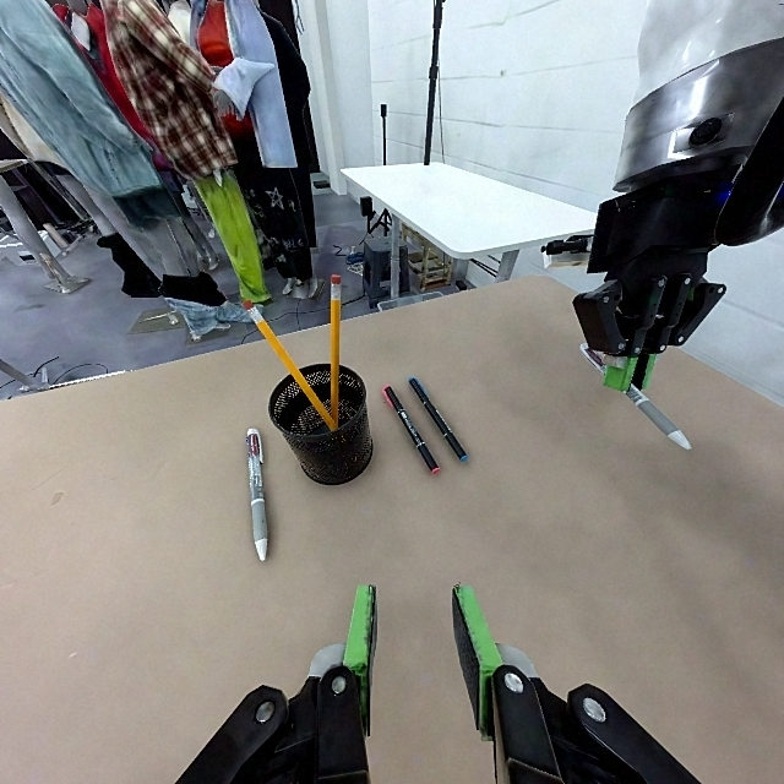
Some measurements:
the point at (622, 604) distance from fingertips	207 millimeters
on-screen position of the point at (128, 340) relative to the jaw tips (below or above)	Above
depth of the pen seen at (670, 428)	230 millimeters
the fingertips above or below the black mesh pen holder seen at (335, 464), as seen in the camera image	Below
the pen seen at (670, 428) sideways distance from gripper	Right 240 millimeters
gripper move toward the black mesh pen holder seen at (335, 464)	Left 63 millimeters / up 37 millimeters / forward 115 millimeters
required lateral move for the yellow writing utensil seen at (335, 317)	Left
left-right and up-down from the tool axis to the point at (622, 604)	Right 175 millimeters / down 67 millimeters
